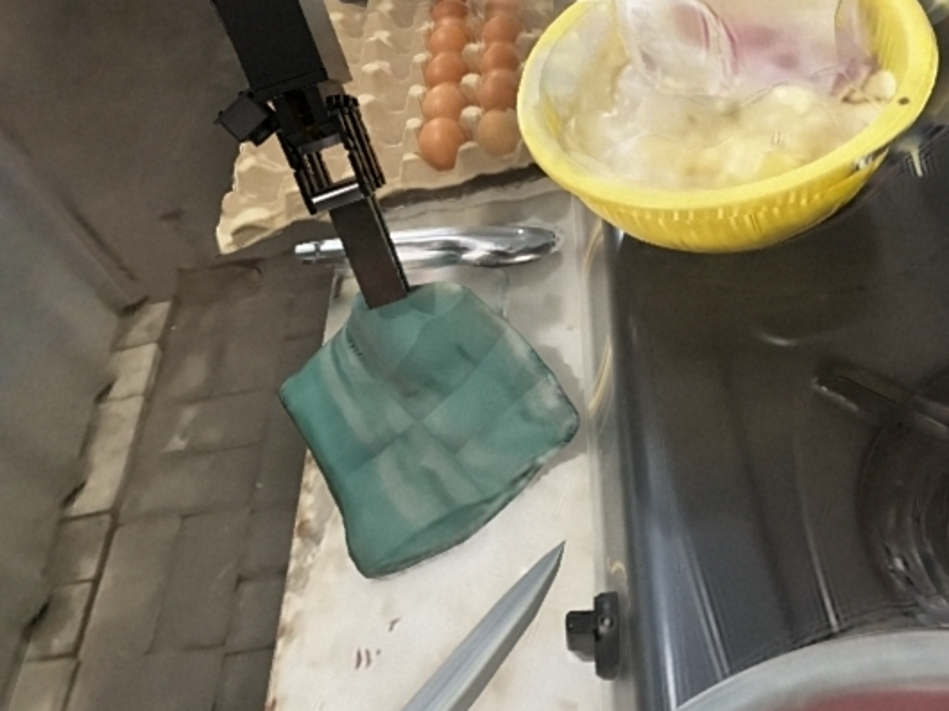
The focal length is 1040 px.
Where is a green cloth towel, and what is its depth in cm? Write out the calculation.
Location: (462, 421)
Opposite edges: (327, 489), (514, 329)
Apparent span = √((514 - 327)² + (489 - 329)²) = 246 px
Real span ≈ 16.1 cm
Distance from the camera = focal length × real span / apparent span = 1040 × 16.1 / 246 = 68.1 cm
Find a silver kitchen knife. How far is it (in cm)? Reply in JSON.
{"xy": [471, 667], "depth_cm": 58.3}
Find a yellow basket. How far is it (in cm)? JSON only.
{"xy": [548, 68], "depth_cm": 58.6}
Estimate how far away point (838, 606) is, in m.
0.442
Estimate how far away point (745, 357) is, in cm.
53.7
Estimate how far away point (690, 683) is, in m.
0.434
